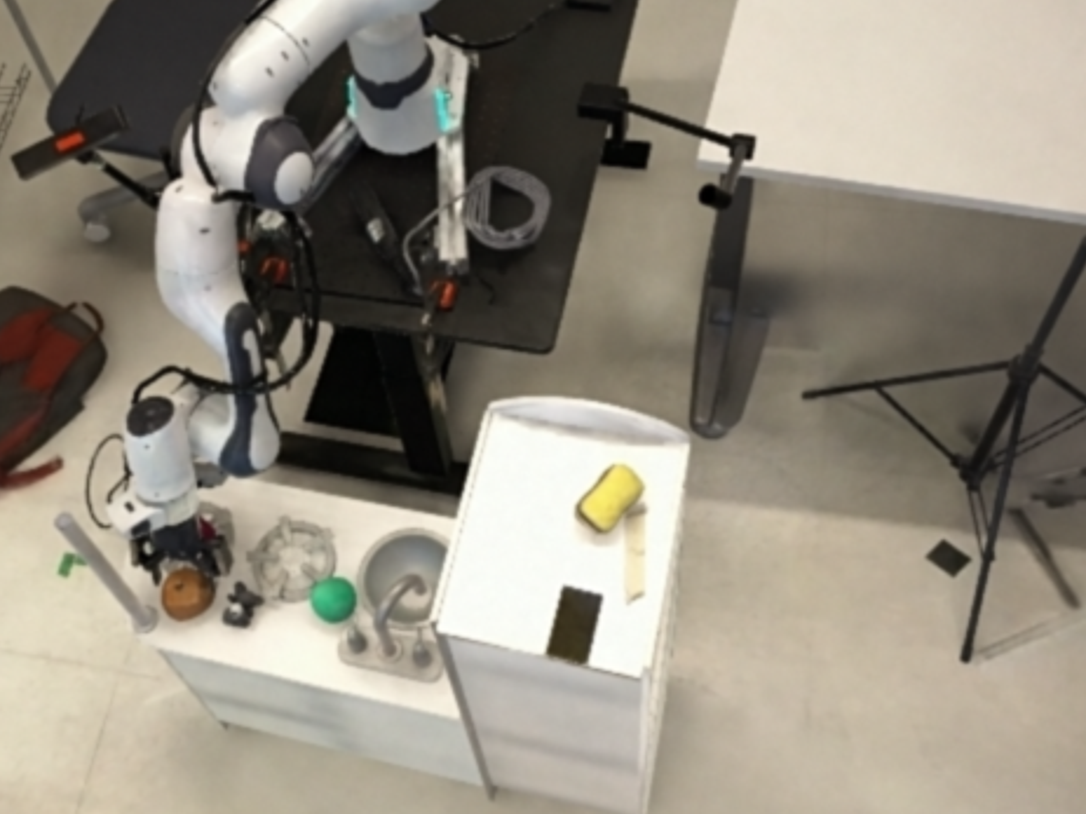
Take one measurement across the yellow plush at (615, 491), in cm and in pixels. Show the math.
Actual span ≈ 8.8 cm
Edge pixels: (584, 526), (633, 471)
Span in the image = √((633 - 584)² + (526 - 471)²) = 74 px
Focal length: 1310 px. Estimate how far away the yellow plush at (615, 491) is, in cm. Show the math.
Depth = focal length · actual span / span in the image = 1310 · 8.8 / 74 = 155.8 cm
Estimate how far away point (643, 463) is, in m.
1.595
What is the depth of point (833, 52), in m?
2.019
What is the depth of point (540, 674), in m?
1.621
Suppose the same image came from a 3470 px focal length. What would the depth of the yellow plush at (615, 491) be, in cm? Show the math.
Depth = focal length · actual span / span in the image = 3470 · 8.8 / 74 = 412.6 cm
